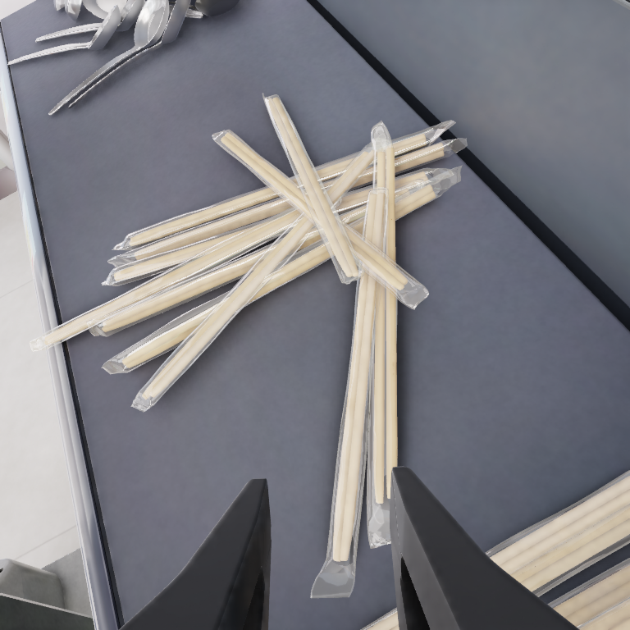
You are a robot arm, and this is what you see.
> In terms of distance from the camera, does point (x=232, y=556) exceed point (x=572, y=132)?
No
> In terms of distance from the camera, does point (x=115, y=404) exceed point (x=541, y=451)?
Yes
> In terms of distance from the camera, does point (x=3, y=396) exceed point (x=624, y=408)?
Yes
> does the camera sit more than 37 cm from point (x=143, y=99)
Yes
